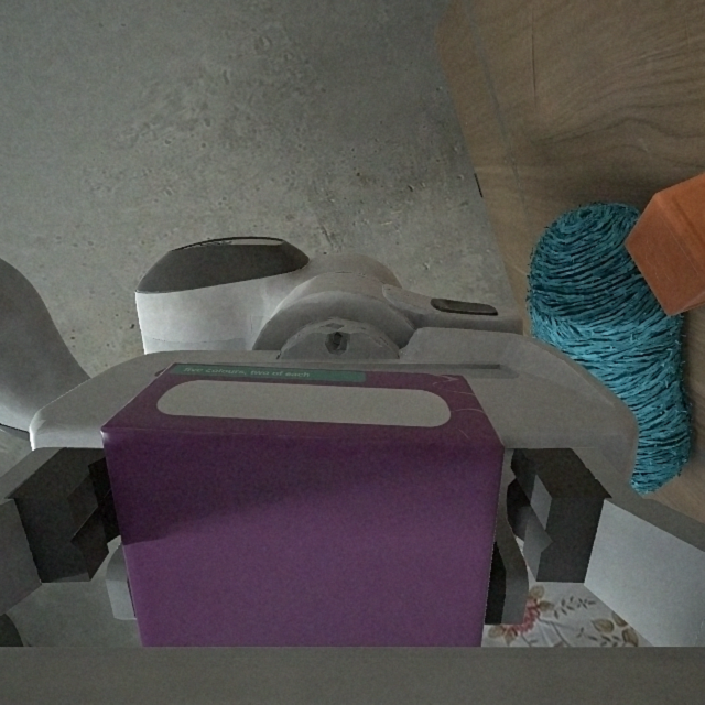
(1) What's the range from the camera to point (236, 449)?
Solution: Approximately 78 mm.
(2) what depth is point (469, 596) at
Solution: Approximately 87 mm.
(3) Estimate how far from the lens point (6, 437) is.
Solution: Approximately 1019 mm.
(4) is point (269, 215) closer than 2000 mm to the camera
Reply YES or NO.
Solution: YES.
(5) How far into the scene is point (238, 167), counting from the camera?
Solution: Approximately 803 mm.
